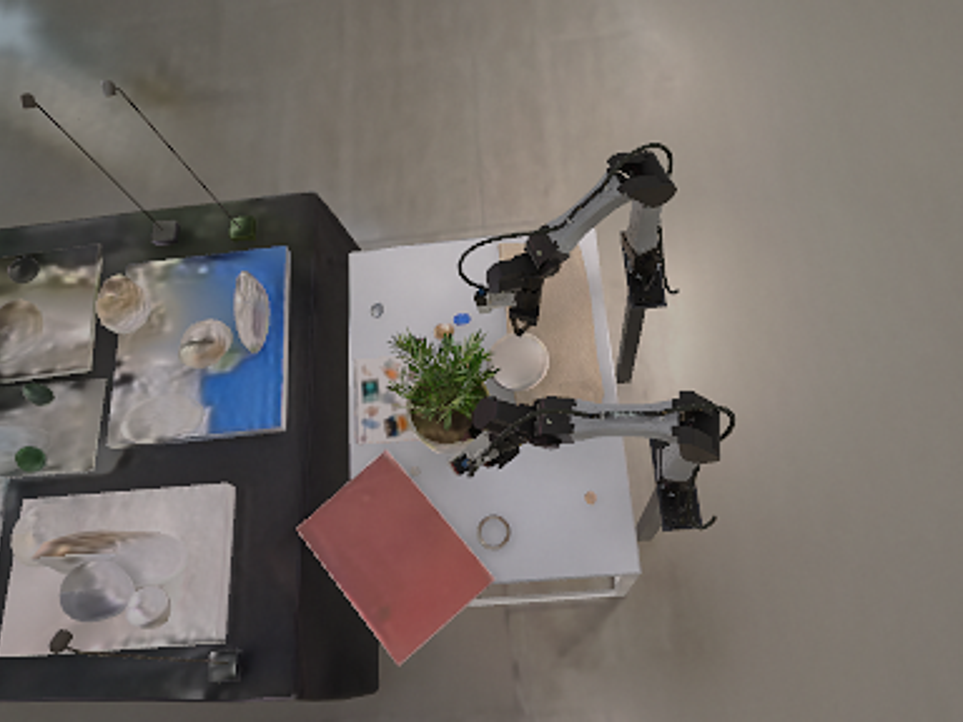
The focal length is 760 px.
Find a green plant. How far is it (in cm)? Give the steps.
Pixel: (455, 389)
Endpoints: (443, 339), (443, 453)
Apparent span = 453 - 339 = 114 px
True span: about 23.8 cm
Distance from the camera = focal length * true span / apparent span = 760 * 23.8 / 114 = 158.7 cm
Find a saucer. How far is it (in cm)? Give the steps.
Pixel: (530, 369)
Endpoints: (517, 335), (517, 390)
Apparent span = 390 - 335 = 55 px
True span: about 12.8 cm
Distance from the camera = focal length * true span / apparent span = 760 * 12.8 / 55 = 176.9 cm
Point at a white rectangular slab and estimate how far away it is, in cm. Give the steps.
Pixel: (94, 565)
Endpoints: (10, 577), (230, 562)
Apparent span = sqrt((230 - 10)^2 + (577 - 562)^2) = 221 px
True span: about 49.4 cm
Distance from the camera = focal length * true span / apparent span = 760 * 49.4 / 221 = 169.9 cm
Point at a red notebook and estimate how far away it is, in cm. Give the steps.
Pixel: (397, 530)
Endpoints: (337, 491), (448, 623)
Apparent span = sqrt((448 - 337)^2 + (623 - 491)^2) = 172 px
True span: about 37.8 cm
Distance from the camera = focal length * true span / apparent span = 760 * 37.8 / 172 = 167.0 cm
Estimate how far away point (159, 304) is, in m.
1.92
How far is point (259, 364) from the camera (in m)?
1.83
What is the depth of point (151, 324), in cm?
190.2
